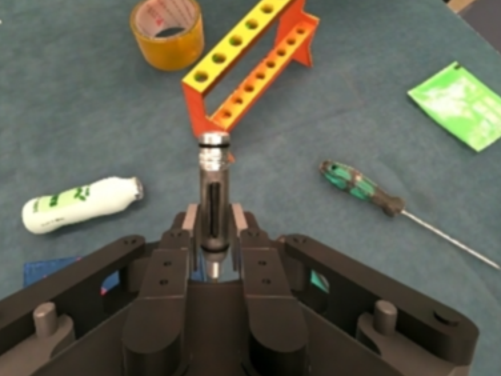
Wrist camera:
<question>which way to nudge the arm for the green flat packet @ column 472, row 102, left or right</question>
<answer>Should be right.</answer>
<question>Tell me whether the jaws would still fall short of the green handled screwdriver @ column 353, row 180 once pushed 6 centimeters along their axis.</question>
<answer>Yes</answer>
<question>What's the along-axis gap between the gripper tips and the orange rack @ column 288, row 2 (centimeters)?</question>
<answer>Something like 13.8 centimeters.</answer>
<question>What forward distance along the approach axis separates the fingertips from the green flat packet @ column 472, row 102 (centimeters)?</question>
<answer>About 17.6 centimeters.</answer>
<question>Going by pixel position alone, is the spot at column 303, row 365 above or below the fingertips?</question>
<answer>The spot at column 303, row 365 appears below the fingertips in the picture.</answer>
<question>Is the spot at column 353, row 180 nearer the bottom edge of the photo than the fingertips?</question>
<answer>No.</answer>
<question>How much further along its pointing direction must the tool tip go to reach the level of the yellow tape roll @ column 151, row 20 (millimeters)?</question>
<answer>Still 254 millimeters.</answer>
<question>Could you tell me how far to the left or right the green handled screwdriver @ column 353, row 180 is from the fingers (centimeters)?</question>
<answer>14.2 centimeters right.</answer>
